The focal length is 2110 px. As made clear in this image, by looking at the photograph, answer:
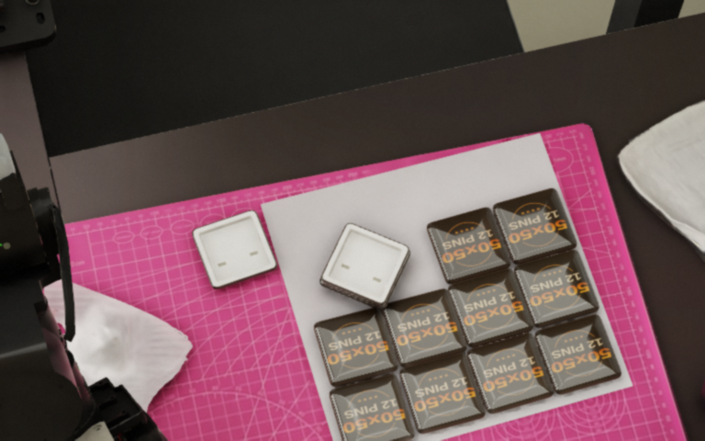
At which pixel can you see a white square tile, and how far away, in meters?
(223, 249), 1.535 meters

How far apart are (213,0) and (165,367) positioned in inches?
22.10

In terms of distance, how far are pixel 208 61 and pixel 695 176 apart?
538mm

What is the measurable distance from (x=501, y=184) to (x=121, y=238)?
28.4 cm

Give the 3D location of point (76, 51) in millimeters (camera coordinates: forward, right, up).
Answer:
(1926, -252, 154)

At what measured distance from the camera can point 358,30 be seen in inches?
76.56

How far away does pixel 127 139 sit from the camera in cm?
189.2

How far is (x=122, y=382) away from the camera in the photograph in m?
1.475

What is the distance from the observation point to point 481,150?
157.7cm

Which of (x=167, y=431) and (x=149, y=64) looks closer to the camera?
(x=167, y=431)

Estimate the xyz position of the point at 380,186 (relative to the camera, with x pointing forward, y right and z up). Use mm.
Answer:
(1562, 21, 26)

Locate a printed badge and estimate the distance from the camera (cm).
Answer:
(526,376), 149.7 cm

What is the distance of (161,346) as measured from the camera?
4.885 feet

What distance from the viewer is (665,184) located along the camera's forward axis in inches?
61.73

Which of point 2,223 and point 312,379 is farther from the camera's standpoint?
point 312,379

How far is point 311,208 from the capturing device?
1553 millimetres

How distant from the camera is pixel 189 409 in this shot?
148.7cm

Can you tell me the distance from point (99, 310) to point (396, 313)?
0.212 metres

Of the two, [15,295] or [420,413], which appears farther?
[420,413]
